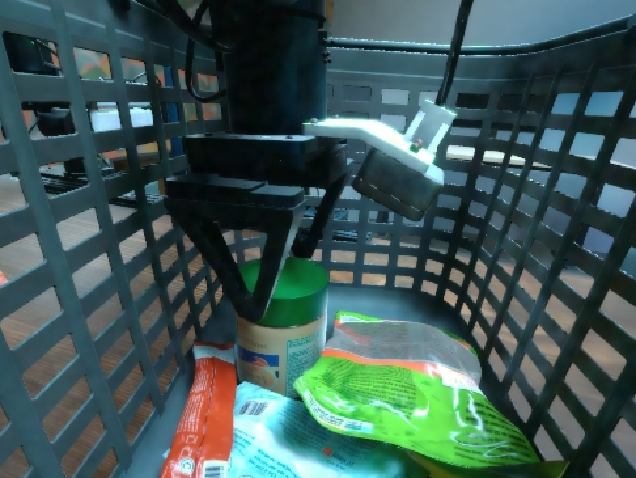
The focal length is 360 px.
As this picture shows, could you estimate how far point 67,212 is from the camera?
0.154m

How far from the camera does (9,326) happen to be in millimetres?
359

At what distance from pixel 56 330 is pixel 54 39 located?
11.7cm

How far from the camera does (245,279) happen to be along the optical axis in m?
0.242

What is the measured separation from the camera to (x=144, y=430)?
0.204 metres

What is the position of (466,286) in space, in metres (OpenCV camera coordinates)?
(0.139, 0.044, 0.332)

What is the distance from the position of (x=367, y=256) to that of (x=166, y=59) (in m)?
0.408

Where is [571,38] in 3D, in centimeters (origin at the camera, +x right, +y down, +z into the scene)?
(16.9, -13.4, 24.1)

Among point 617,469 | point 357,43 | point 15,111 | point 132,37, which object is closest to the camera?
point 15,111

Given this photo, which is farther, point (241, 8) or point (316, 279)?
point (316, 279)

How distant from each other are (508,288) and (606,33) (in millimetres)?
167

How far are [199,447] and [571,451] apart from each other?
0.190m

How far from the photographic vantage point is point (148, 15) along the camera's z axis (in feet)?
0.723

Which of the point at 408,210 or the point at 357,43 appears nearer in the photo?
the point at 408,210

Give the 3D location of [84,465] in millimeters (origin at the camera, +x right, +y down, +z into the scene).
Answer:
(-105, 101, 159)

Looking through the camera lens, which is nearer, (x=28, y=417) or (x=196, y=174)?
(x=28, y=417)

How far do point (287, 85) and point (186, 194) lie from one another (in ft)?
0.245

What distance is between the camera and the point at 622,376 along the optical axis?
0.157m

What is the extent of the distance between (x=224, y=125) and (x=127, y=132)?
0.138 m

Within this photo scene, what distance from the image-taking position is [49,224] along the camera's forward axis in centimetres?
14.3

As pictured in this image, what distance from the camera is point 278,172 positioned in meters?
0.197

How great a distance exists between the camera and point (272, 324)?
22.7 centimetres

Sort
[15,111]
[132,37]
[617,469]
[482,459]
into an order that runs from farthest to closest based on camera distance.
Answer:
[132,37], [482,459], [617,469], [15,111]
